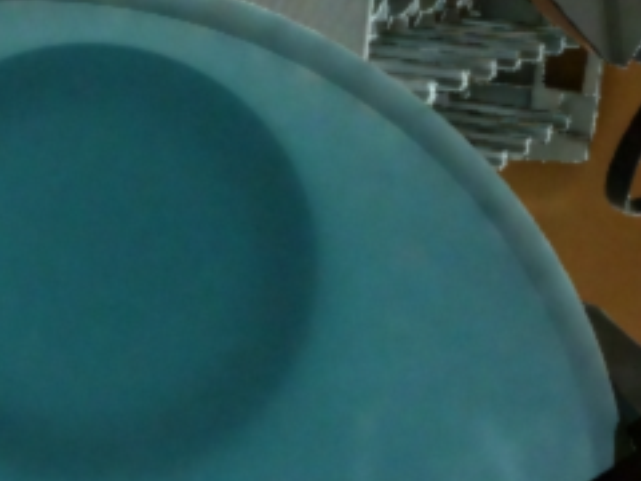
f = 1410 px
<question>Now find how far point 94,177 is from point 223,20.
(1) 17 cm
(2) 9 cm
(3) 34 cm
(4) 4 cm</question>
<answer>(2) 9 cm</answer>
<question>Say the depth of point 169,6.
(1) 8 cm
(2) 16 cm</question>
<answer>(1) 8 cm</answer>
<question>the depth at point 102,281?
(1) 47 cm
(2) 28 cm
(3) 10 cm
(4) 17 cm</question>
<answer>(4) 17 cm</answer>
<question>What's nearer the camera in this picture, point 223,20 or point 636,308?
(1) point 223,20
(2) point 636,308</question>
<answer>(1) point 223,20</answer>
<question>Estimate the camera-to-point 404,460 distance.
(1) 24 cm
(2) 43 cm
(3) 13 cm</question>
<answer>(3) 13 cm</answer>
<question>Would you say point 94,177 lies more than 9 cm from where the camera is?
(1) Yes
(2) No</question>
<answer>(1) Yes</answer>
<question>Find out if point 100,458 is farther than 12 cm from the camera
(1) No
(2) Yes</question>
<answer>(2) Yes</answer>
